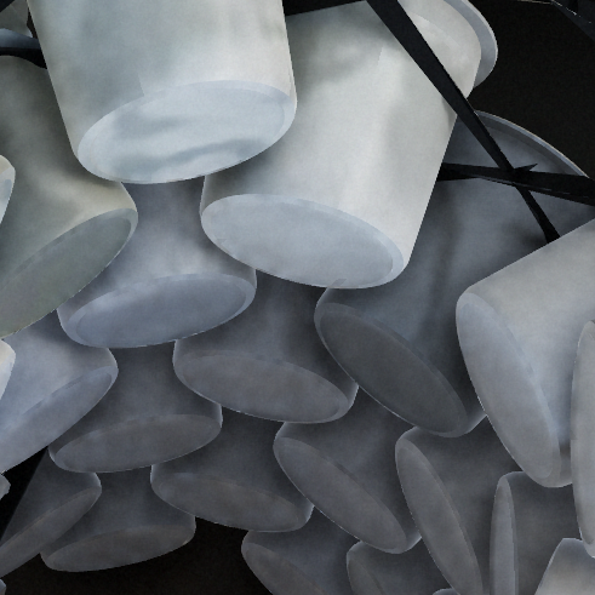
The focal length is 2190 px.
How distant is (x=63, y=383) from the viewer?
411mm

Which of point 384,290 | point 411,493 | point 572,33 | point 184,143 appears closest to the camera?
point 184,143

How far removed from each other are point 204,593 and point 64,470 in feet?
0.279

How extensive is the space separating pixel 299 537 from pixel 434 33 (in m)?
0.166

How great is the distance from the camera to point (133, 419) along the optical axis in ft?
1.457

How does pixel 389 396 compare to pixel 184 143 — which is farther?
pixel 389 396

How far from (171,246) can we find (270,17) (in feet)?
0.195

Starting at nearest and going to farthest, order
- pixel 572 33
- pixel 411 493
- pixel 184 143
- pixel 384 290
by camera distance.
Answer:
pixel 184 143, pixel 384 290, pixel 411 493, pixel 572 33

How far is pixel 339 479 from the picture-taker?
45.5 cm

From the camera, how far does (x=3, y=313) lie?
1.213 feet

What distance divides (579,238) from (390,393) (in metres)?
0.062

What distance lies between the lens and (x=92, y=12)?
33.7 cm

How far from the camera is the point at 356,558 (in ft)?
1.575

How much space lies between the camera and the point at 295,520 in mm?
493

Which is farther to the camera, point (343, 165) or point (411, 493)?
point (411, 493)

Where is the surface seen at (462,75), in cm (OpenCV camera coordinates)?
(2.9, -3.9, 38.3)

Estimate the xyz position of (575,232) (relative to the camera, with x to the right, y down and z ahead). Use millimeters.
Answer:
(47, -11, 373)

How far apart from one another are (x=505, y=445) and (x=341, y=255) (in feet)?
0.144

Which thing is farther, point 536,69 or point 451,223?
point 536,69

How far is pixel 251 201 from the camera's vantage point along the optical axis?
36.8cm

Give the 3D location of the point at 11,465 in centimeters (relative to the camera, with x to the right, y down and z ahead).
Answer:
(-5.7, 3.4, 43.6)

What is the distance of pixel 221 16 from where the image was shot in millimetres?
337

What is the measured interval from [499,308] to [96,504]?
0.169 metres
